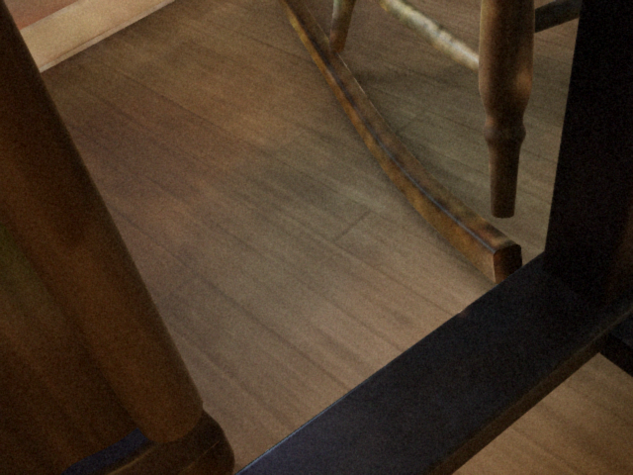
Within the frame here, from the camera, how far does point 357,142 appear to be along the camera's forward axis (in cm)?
78.2

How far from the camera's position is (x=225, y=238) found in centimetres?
70.1

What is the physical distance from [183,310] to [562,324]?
1.154 ft

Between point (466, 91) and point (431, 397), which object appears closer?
point (431, 397)

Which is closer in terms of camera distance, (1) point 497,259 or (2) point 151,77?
(1) point 497,259

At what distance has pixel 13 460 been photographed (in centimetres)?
38.2

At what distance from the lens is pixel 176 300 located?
651 millimetres

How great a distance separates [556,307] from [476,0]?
0.661m

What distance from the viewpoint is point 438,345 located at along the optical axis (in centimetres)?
43.8

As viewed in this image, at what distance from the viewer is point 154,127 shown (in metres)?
0.864

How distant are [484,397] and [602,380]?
175 mm

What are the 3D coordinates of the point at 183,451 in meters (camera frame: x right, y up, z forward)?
(-0.089, -0.143, 0.449)

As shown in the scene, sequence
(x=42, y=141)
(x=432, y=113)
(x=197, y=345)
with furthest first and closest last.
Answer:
(x=432, y=113) → (x=197, y=345) → (x=42, y=141)

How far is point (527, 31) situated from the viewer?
0.466 metres

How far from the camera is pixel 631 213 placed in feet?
1.262

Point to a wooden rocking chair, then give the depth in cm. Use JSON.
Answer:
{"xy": [506, 80], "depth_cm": 48.0}

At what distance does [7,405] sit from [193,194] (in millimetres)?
417

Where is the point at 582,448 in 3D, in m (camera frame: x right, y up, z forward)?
(0.195, -0.155, 0.494)
